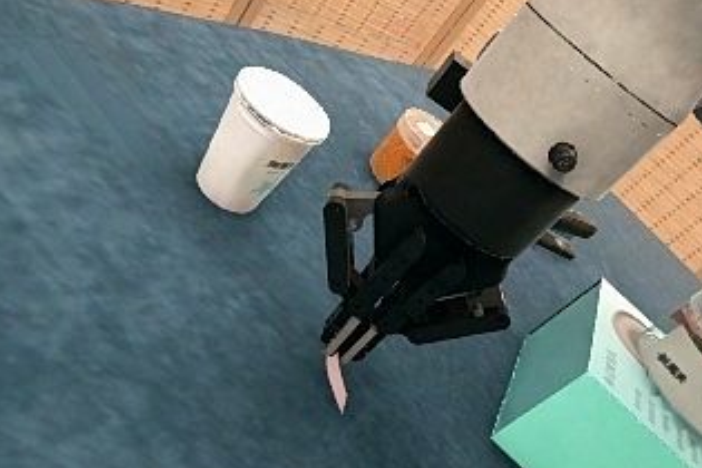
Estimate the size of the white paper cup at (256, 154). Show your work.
Physical size ≈ 10.6 cm
Edges: (229, 210), (293, 82)
Size in the image = √((293 − 229)² + (210 − 82)²) = 143 px
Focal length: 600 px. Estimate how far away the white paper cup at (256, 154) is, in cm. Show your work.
Depth = focal length × physical size ÷ size in the image = 600 × 10.6 ÷ 143 = 44.5 cm
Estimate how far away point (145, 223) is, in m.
0.388
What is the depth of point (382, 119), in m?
0.746
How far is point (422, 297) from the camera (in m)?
0.332
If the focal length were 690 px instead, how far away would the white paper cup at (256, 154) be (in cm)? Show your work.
Depth = focal length × physical size ÷ size in the image = 690 × 10.6 ÷ 143 = 51.1 cm
